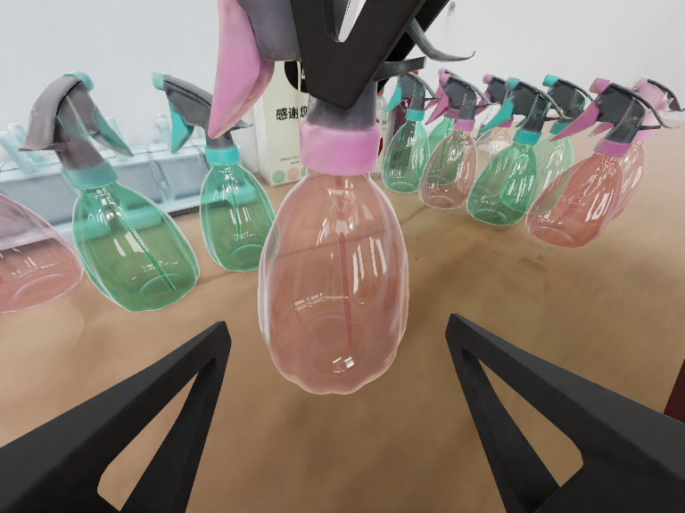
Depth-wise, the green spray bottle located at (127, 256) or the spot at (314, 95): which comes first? Going with the spot at (314, 95).
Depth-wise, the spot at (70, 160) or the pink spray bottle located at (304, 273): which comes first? Going with the pink spray bottle located at (304, 273).
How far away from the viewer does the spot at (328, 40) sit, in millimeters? Its depth is about 65 millimeters.
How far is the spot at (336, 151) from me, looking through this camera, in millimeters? Depth: 85 millimeters.
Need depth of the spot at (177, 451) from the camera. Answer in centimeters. Roughly 8.2 centimeters.
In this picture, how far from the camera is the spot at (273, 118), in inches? It's roughly 16.8 inches from the lens.
